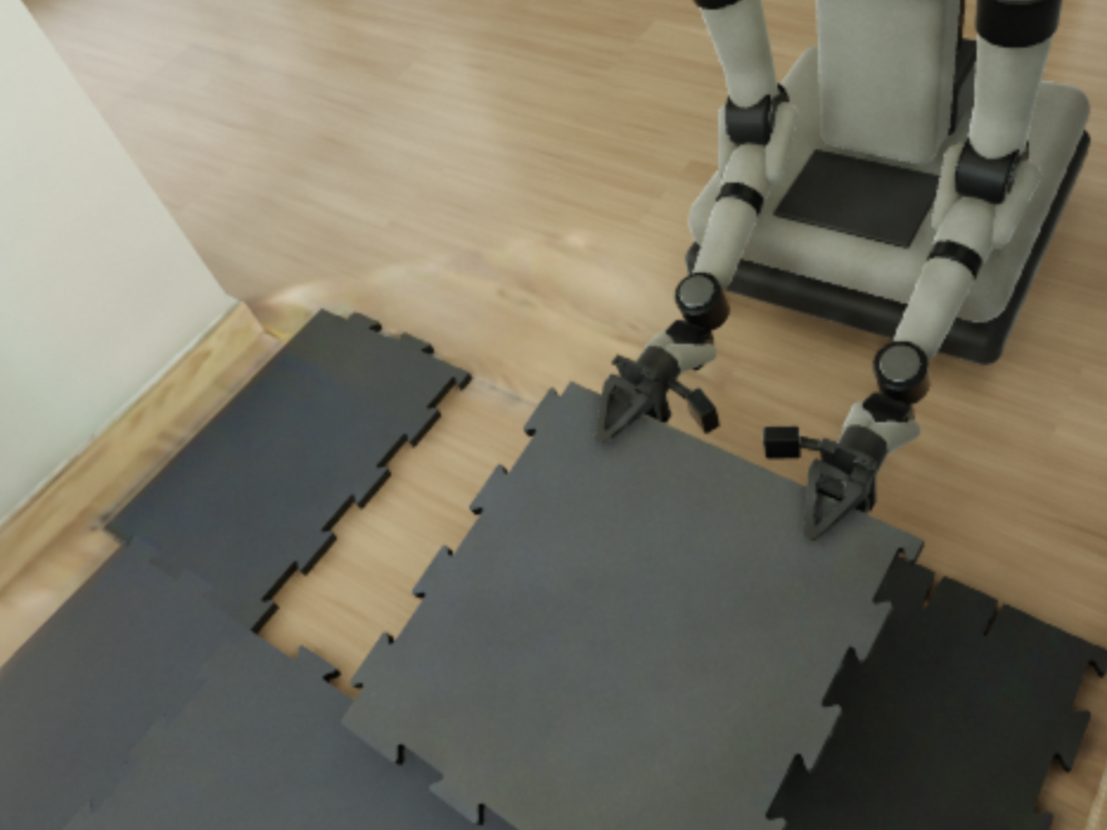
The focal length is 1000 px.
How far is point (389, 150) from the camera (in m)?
2.01
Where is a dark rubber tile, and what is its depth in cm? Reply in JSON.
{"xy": [333, 392], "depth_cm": 158.2}
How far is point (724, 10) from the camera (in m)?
1.26
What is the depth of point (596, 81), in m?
2.05
